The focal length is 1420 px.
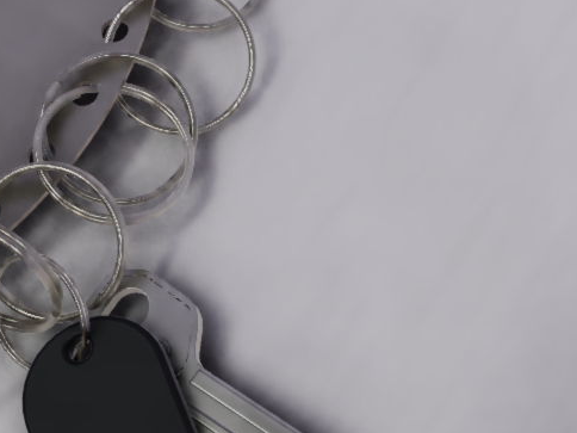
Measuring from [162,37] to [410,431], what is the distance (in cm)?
7.5

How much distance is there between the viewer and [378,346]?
0.662ft

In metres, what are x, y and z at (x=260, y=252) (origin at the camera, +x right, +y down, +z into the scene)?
(-0.004, 0.005, 0.210)

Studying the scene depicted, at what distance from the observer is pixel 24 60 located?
217mm

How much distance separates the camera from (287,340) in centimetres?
20.4

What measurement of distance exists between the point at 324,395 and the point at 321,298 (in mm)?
14

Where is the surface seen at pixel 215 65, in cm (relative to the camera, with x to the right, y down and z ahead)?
(-1.1, -2.4, 22.3)

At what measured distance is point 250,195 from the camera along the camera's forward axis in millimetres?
214

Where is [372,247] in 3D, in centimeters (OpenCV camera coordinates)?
(1.2, 0.5, 20.8)

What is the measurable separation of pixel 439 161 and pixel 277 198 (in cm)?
2.5

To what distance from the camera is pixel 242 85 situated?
22.1 cm

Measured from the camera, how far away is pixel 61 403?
0.648 ft

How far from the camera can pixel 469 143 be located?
21.2 cm

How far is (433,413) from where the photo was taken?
197 millimetres

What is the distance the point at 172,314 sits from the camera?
0.20 meters
